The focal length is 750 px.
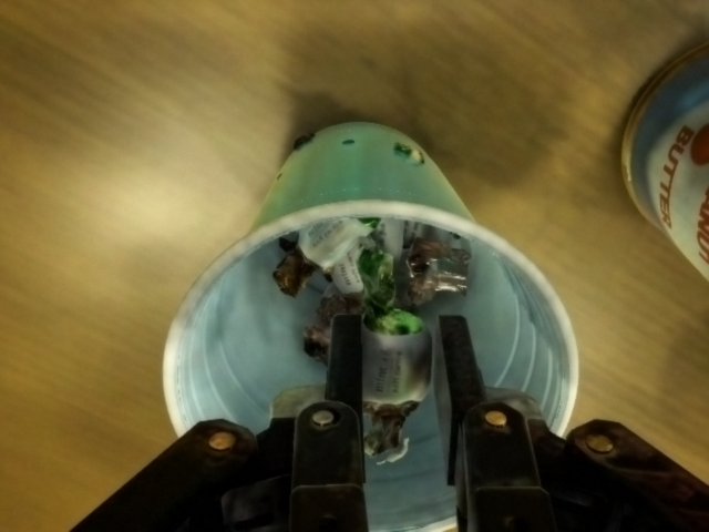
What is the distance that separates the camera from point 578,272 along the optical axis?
29.6 centimetres

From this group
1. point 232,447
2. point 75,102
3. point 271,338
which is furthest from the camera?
point 75,102

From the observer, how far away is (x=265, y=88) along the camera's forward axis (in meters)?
0.261

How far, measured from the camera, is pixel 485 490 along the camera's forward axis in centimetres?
12.0

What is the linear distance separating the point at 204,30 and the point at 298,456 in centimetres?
16.9

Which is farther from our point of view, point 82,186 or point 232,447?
point 82,186

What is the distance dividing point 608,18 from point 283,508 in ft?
0.646

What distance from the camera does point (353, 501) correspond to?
4.60 inches

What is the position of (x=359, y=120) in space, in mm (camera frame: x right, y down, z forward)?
(2, -52, 267)

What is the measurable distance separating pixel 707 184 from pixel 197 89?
16.5 centimetres

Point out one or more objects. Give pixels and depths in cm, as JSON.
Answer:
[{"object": "wrapped mint", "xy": [422, 270], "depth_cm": 24.3}]

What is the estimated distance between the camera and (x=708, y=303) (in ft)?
0.998

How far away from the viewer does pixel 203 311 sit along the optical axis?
6.95 inches

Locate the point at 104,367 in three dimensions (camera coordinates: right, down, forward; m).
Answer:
(-0.103, 0.042, 0.312)

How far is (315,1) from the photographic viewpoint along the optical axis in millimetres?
249

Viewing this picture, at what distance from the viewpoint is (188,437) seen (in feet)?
0.448

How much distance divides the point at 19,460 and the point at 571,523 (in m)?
0.274

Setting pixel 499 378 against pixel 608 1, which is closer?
pixel 499 378
